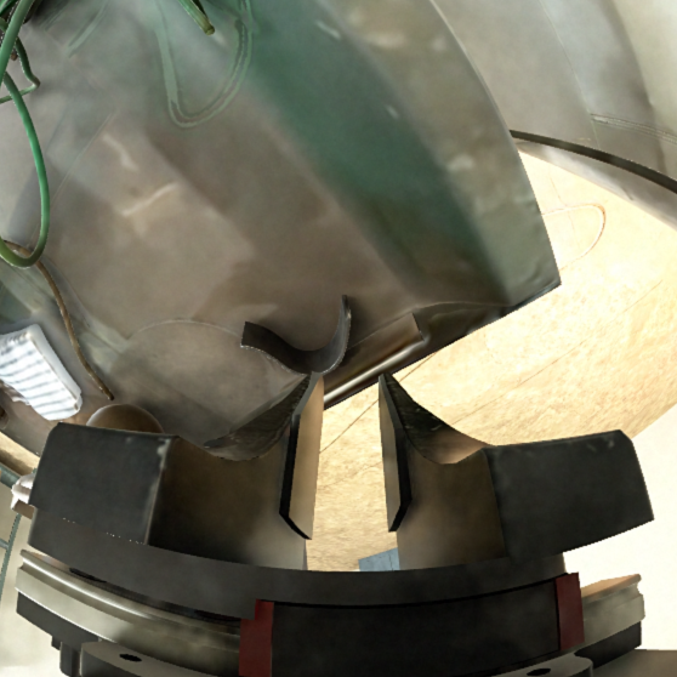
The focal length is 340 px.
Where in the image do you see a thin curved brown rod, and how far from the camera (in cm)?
(69,325), 16.8 cm

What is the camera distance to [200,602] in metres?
0.022

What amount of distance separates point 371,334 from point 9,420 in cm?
36.6

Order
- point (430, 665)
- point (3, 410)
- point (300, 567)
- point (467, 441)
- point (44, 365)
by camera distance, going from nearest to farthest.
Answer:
point (430, 665) < point (467, 441) < point (300, 567) < point (44, 365) < point (3, 410)

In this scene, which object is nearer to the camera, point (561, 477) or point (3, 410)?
point (561, 477)

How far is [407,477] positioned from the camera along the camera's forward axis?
0.077 meters

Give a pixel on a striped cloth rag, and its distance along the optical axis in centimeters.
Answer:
[38, 362], 16.8 centimeters

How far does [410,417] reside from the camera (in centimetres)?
8.9

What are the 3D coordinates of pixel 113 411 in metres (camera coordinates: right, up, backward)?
(-0.139, -0.045, -0.178)

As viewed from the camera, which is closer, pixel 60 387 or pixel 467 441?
pixel 467 441

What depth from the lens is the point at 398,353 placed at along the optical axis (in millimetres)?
184

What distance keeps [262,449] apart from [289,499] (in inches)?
0.71

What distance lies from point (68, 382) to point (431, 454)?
0.796ft

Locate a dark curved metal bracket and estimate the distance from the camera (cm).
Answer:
[255,337], 18.9 cm

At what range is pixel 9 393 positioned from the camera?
19.2 centimetres

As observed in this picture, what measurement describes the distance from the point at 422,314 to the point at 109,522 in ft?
0.610

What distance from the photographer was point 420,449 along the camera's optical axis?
0.066 metres

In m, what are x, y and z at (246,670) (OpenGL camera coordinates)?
(-0.008, -0.028, -0.018)

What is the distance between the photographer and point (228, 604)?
22mm

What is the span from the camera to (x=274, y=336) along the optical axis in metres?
0.201
